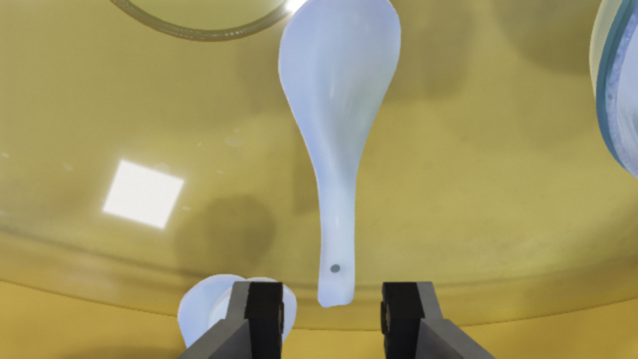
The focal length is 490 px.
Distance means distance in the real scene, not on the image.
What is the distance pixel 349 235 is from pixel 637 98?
0.404 ft

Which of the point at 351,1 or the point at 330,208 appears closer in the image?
the point at 351,1

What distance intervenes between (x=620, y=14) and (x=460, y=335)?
3.99 inches

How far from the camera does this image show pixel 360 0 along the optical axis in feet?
0.549

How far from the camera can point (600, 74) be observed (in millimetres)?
150

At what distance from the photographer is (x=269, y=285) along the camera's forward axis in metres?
0.144

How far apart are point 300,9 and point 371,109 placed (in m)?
0.046

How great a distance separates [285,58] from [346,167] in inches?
1.97

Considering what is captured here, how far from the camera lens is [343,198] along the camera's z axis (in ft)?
0.652

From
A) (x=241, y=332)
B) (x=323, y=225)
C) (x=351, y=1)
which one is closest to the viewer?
(x=241, y=332)

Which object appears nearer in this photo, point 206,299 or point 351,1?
point 351,1

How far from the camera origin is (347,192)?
0.198 meters

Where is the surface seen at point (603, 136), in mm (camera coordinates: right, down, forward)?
(95, -14, 163)

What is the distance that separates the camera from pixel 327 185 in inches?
7.74

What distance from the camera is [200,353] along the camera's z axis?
121mm

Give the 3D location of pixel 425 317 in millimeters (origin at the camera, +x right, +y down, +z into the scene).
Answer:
(29, 38, 133)

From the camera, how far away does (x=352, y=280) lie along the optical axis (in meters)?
0.213
